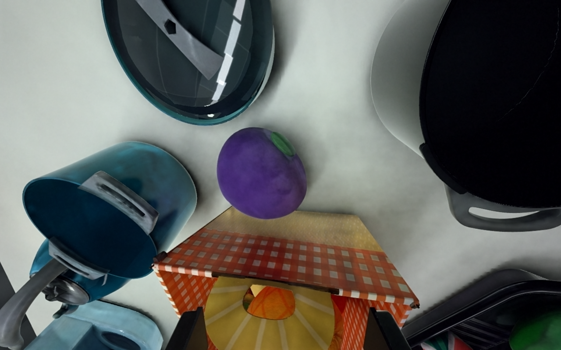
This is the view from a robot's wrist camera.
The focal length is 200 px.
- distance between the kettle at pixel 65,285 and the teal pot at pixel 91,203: 11.6 cm
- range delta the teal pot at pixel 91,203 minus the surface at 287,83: 5.3 cm
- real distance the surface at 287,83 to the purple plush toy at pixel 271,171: 7.6 cm
